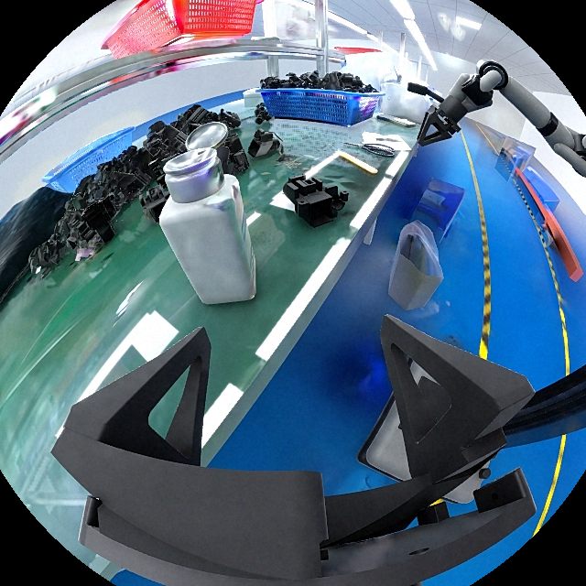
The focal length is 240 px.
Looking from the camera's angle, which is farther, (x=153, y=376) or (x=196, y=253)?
(x=196, y=253)

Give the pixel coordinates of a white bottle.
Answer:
(212, 257)

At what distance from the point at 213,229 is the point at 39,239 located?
23.35 inches

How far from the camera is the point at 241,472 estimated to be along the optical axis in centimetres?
3.4

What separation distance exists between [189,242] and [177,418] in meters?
0.115

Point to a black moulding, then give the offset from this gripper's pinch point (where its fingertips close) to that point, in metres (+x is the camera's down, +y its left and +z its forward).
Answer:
[102,213], offset (-0.140, 0.293, 0.149)

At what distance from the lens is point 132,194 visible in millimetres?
362

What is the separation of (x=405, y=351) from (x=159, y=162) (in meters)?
0.462

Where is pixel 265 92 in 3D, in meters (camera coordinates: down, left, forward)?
(-0.665, 0.093, 0.582)

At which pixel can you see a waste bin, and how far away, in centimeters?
[416, 265], 80.9 centimeters

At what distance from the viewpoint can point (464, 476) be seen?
0.055 metres

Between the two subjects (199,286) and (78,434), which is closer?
(78,434)

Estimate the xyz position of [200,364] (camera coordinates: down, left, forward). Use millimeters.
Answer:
(34, 44, 102)

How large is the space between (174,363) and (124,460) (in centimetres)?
4.7

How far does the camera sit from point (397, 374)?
9.6 centimetres

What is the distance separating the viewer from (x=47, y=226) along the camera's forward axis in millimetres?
328

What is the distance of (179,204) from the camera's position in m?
0.136

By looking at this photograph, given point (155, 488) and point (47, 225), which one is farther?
point (47, 225)

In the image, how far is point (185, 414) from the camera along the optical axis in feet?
0.289

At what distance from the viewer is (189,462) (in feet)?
0.241

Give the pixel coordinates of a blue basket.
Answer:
(358,112)
